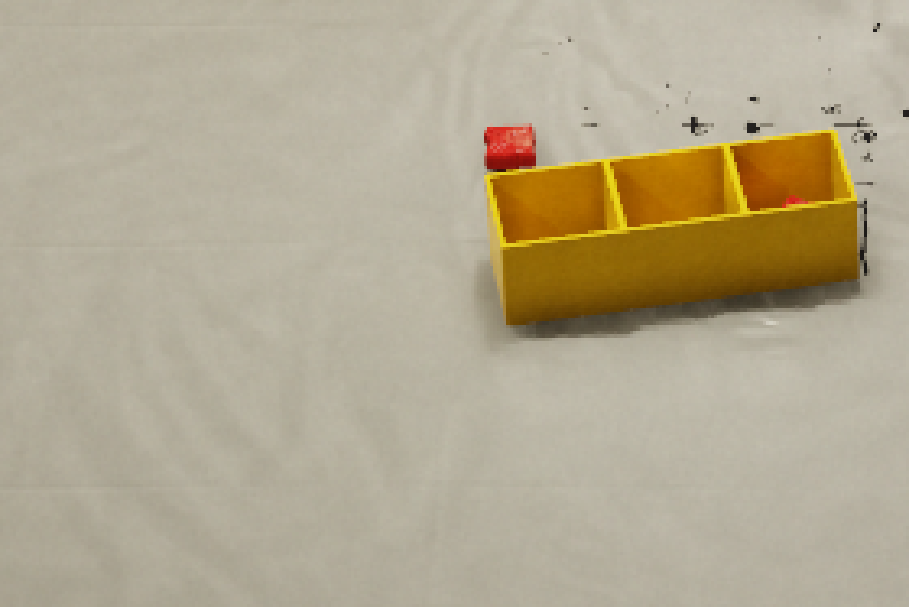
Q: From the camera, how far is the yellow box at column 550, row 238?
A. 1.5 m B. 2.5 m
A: B
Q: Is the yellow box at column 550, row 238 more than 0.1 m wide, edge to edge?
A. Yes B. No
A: B
